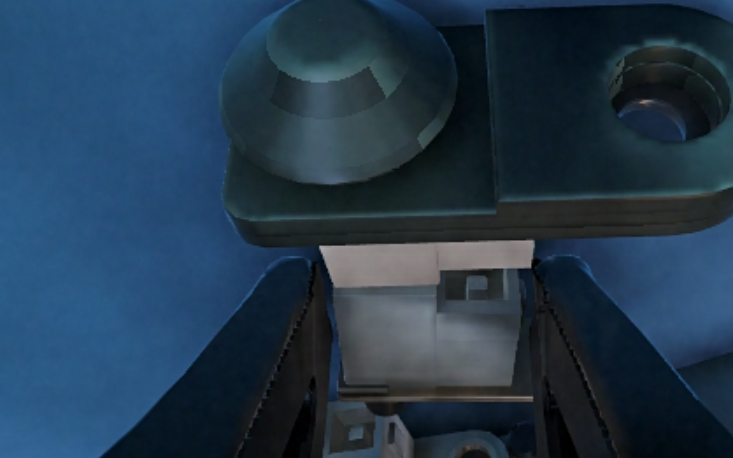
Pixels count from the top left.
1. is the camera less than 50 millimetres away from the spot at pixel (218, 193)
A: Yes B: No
B
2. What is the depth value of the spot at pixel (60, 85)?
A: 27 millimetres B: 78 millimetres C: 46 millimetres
B
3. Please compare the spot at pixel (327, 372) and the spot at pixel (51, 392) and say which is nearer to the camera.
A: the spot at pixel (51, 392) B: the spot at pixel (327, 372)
B
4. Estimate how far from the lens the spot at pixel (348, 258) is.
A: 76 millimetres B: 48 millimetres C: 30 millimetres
A
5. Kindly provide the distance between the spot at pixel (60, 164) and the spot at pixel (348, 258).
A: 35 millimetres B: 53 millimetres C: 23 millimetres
A
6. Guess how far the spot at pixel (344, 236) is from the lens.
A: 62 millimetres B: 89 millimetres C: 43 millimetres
A
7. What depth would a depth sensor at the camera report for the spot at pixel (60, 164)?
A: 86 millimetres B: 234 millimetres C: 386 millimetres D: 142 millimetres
A
